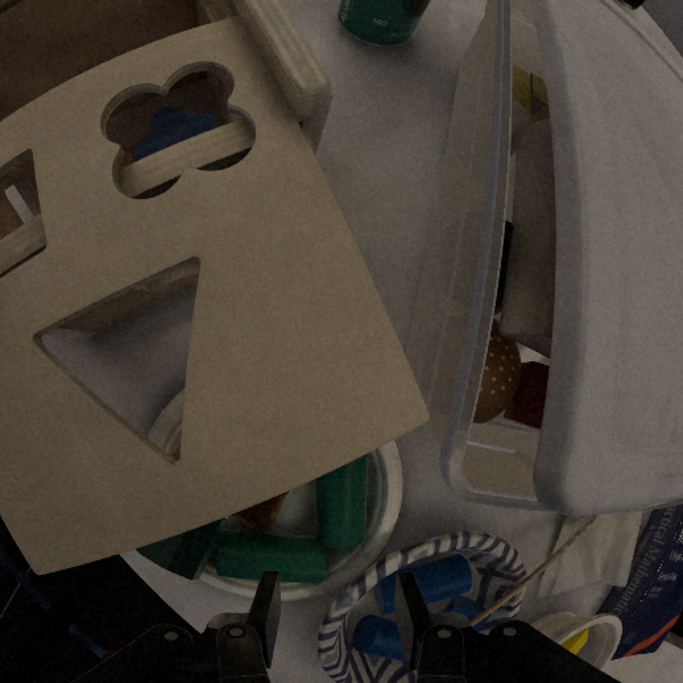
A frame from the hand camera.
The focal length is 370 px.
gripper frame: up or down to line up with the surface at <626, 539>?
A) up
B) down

B)

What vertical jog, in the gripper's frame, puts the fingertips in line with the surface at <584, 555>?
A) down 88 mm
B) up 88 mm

A)

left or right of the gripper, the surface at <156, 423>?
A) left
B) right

A)

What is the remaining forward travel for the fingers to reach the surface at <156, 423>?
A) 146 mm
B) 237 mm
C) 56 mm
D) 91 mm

C)

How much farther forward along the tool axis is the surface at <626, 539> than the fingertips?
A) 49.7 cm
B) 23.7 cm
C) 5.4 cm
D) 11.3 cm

D)

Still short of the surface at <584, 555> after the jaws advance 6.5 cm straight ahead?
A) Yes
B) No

A)

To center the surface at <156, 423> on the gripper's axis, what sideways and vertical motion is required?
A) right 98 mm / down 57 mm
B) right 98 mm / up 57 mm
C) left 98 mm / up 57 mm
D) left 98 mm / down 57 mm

C)

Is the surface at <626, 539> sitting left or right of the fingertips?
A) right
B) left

A)

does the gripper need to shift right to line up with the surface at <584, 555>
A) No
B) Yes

B)

